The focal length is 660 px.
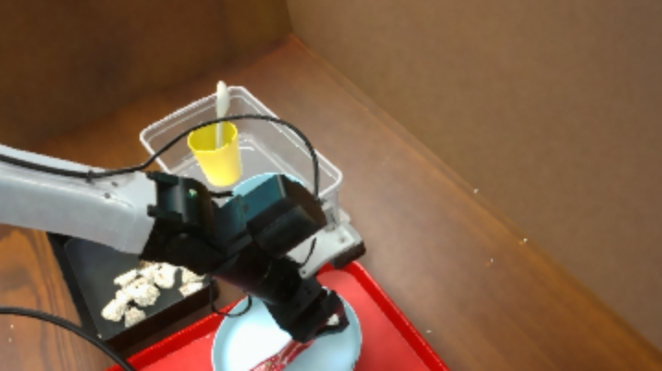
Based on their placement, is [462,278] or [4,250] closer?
[462,278]

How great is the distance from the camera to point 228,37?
51.61 inches

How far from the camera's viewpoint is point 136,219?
0.568 metres

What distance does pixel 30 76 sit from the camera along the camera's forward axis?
115.1cm

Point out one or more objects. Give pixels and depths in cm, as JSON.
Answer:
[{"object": "yellow cup", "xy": [221, 169], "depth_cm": 101.2}]

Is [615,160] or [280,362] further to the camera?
[280,362]

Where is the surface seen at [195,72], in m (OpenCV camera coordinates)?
(-0.269, -0.224, 1.313)

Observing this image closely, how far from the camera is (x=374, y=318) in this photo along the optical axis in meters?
0.829

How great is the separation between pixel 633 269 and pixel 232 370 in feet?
1.576

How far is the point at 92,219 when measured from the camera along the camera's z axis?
0.565 meters

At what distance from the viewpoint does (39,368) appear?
0.850 m

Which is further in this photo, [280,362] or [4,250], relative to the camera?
[4,250]

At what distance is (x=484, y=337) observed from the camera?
79.4cm

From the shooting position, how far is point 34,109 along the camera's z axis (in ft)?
3.886

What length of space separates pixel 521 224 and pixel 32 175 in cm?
62.8

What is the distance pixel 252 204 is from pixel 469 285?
35.7cm

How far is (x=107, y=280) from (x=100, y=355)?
0.127m

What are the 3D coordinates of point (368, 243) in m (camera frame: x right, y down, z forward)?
(0.053, 0.082, 0.929)
